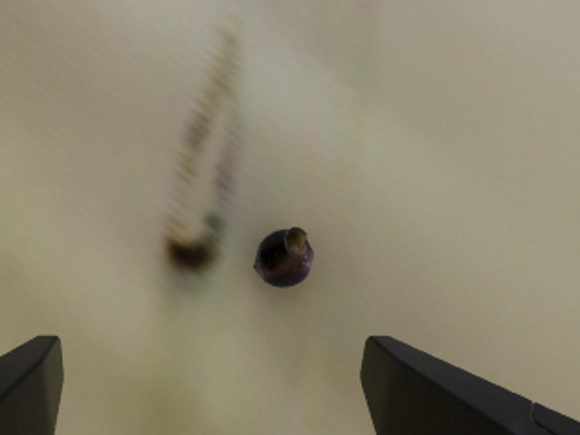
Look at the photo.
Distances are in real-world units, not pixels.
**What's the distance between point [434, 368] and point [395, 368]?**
about 0.7 cm

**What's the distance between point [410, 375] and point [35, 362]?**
about 6.1 cm

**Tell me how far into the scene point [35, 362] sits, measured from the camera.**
about 8.4 cm

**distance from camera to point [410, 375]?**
about 9.3 cm

